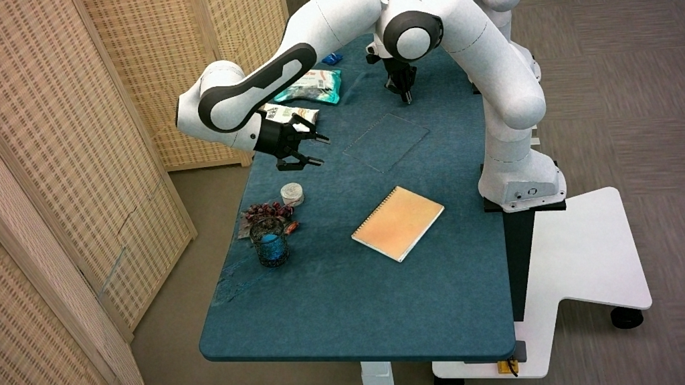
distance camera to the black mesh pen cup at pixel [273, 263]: 1.67 m
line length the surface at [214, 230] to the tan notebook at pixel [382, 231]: 1.31 m
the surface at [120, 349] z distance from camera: 2.18 m
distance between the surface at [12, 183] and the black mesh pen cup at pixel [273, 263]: 0.73 m
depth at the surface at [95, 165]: 2.14 m
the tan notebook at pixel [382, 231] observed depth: 1.68 m
